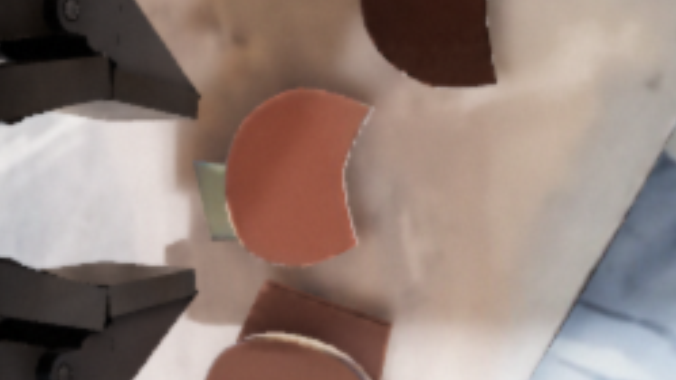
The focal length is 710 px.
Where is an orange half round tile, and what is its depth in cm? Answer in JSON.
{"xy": [294, 199], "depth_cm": 17.1}
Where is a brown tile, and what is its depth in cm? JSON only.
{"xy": [373, 337], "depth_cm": 16.8}
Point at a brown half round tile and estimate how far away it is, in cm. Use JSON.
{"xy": [280, 378], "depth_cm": 16.6}
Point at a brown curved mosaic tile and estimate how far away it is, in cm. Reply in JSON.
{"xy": [441, 39], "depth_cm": 17.1}
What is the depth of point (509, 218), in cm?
17.0
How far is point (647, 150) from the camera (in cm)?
16.6
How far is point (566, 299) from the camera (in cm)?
16.6
